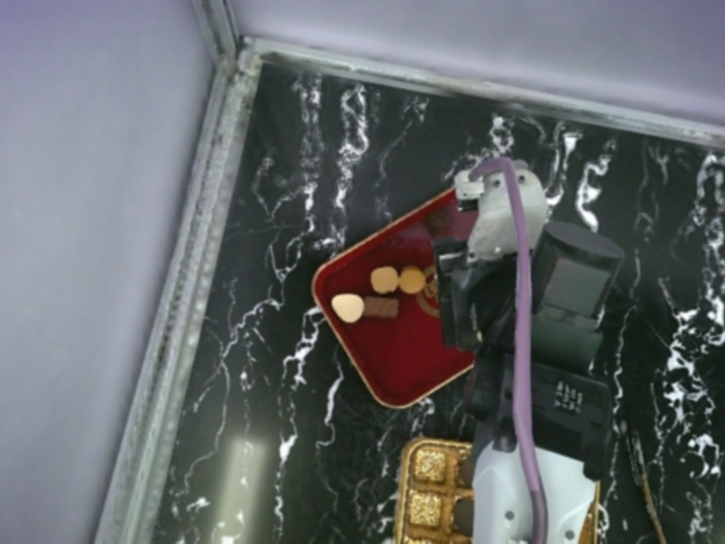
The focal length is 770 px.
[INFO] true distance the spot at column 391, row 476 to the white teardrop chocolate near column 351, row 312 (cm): 17
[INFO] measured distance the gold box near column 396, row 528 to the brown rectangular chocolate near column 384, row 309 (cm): 21
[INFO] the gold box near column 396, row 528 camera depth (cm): 74
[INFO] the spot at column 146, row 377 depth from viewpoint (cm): 80
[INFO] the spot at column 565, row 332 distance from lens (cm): 50
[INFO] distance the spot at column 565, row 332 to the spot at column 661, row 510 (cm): 38
